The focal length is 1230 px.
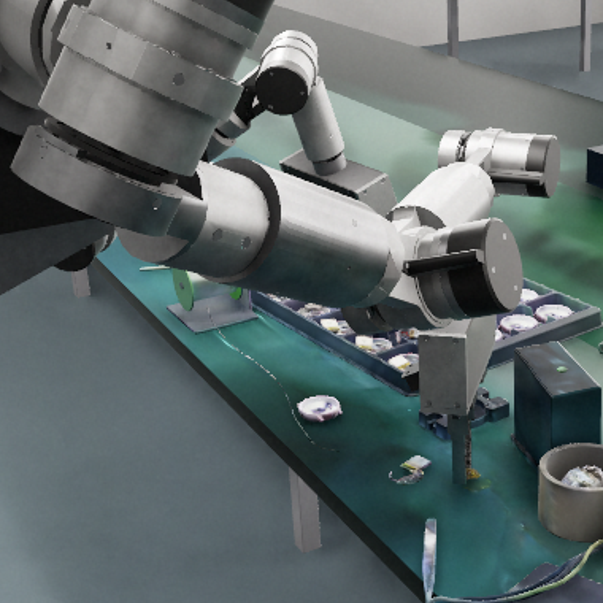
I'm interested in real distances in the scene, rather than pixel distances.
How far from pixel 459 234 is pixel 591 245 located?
105.9 centimetres

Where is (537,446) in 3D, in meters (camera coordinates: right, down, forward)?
(0.233, 0.143, 1.207)

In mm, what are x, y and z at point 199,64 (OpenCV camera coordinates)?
(-43, -100, 526)

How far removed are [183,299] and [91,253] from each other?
1.128ft

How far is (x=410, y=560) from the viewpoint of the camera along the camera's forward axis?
1.091 meters

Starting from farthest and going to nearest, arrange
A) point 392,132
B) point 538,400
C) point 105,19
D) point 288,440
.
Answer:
point 392,132, point 288,440, point 538,400, point 105,19

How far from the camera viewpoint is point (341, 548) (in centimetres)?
244.7

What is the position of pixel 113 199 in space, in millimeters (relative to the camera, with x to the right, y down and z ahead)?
(-79, -44, 531)

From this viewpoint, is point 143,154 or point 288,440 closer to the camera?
point 143,154

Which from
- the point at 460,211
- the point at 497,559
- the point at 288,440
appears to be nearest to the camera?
the point at 460,211

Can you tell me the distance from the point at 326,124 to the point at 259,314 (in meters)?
0.388

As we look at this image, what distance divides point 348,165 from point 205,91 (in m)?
0.832

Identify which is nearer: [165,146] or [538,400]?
[165,146]

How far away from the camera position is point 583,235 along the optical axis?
6.028 ft

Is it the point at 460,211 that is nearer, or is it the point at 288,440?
the point at 460,211

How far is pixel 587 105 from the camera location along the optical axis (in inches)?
101.52

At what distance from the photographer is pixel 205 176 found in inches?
23.38

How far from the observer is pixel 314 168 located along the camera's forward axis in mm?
1355

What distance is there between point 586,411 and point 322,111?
0.423 meters

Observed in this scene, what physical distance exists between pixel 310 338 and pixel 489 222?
0.774 metres

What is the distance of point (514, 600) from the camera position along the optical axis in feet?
3.281

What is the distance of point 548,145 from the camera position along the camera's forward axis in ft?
3.377

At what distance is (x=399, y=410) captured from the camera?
1.357 m
